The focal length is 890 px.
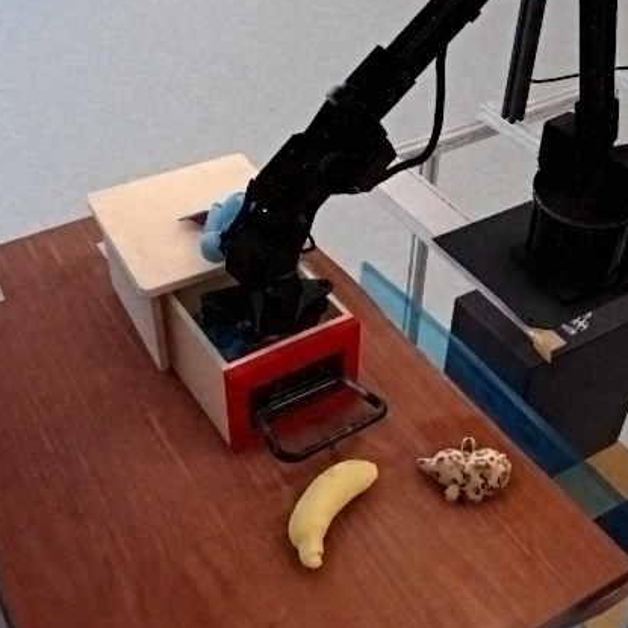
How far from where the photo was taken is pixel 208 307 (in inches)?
25.83

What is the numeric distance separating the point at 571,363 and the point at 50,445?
0.723 metres

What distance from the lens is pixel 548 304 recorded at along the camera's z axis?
2.704ft

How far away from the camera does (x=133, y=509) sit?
25.98 inches

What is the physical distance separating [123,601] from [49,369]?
9.57 inches

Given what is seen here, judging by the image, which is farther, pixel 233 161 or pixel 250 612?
pixel 233 161

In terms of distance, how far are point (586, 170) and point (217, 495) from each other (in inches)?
16.54

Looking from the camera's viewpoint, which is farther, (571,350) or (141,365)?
(571,350)

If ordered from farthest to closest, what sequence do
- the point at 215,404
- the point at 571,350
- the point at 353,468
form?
the point at 571,350 > the point at 215,404 > the point at 353,468

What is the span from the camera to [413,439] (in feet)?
2.341

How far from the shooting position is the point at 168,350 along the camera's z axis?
0.764m

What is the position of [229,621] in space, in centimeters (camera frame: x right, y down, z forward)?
(-5.7, 20.7, 59.3)

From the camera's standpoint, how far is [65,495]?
0.669 metres

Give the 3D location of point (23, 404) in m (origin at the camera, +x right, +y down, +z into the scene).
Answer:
(-0.242, 0.076, 0.737)

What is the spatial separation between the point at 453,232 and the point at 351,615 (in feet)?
1.435

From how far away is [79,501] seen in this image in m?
0.665

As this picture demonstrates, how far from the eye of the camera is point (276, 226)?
59.0cm

